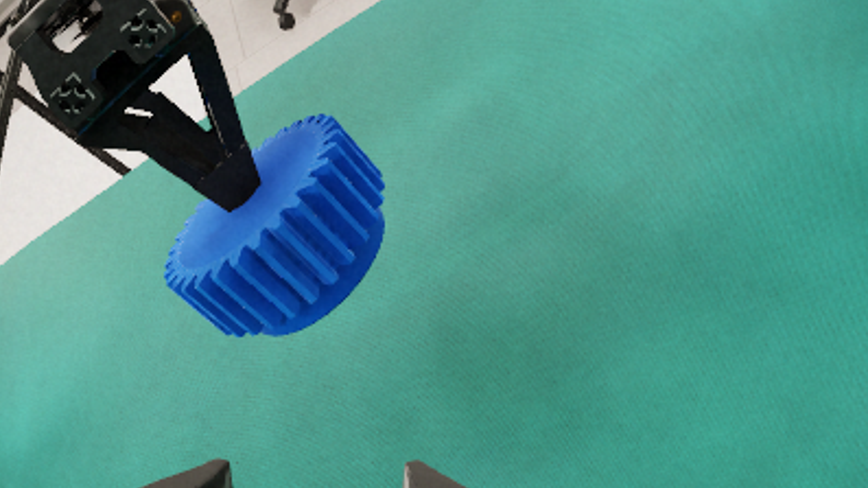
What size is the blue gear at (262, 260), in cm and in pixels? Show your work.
Physical size ~ 8.8 cm
Opposite edges: (207, 319), (364, 155)
Size in the image = sqrt((364 - 207)**2 + (319 - 155)**2) = 227 px
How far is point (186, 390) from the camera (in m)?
0.36
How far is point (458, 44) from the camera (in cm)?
39.9
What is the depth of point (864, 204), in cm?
22.1
